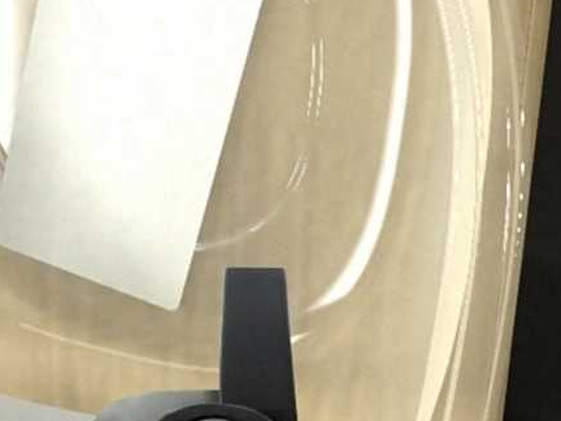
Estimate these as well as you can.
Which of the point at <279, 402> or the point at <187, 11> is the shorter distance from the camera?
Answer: point at <279, 402>
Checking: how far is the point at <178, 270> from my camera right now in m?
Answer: 0.314
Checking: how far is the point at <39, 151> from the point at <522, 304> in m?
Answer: 0.829
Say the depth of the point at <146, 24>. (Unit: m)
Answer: 0.296
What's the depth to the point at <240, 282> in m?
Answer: 0.157
